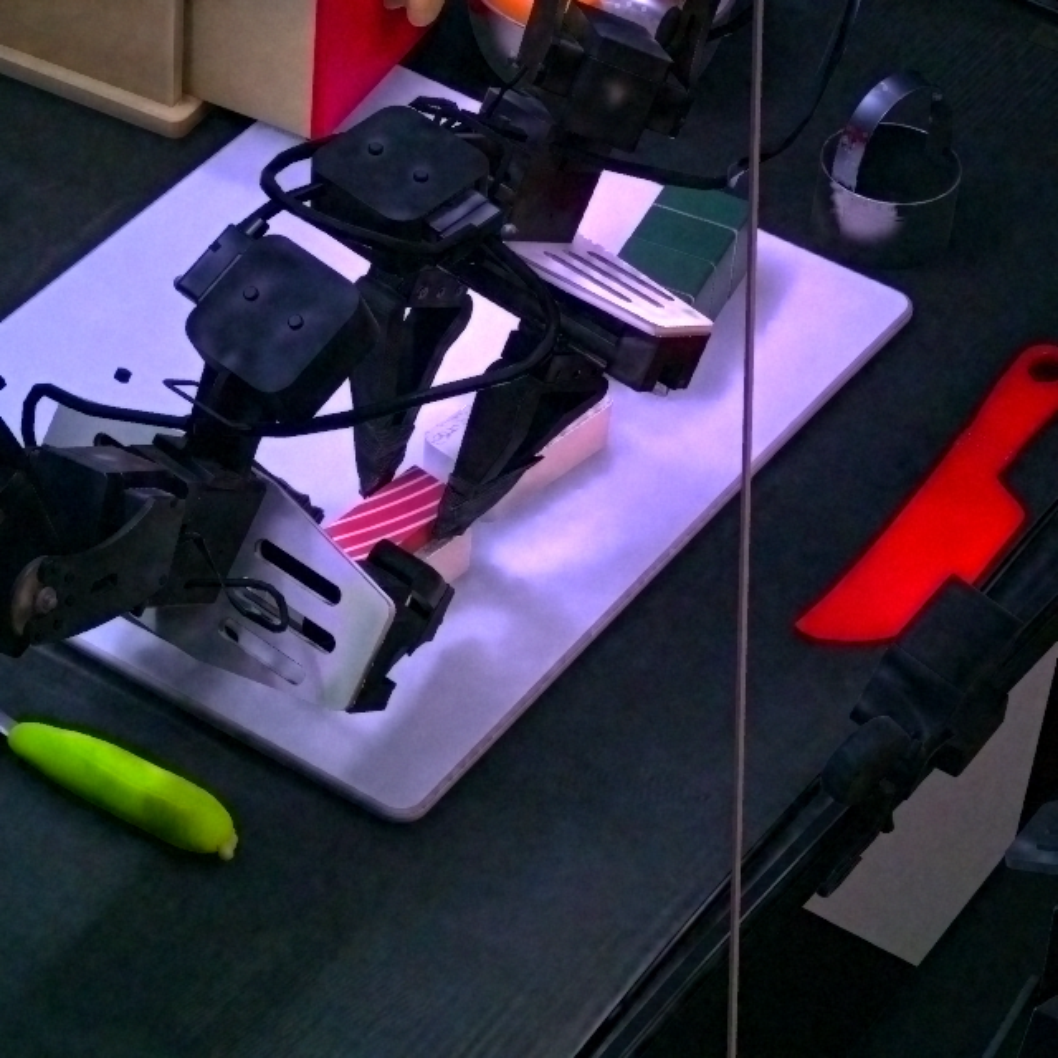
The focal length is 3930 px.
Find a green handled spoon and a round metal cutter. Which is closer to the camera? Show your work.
Green handled spoon: at (161, 805), depth ~ 132.9 cm
Round metal cutter: at (896, 247), depth ~ 160.0 cm
Depths: 132.9 < 160.0
Closer to the camera: green handled spoon
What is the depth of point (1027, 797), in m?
2.201
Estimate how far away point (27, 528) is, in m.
1.193
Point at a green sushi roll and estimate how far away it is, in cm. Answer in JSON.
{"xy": [658, 220], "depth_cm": 154.6}
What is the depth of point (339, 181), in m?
1.292
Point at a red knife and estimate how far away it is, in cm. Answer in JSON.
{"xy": [936, 538], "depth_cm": 148.2}
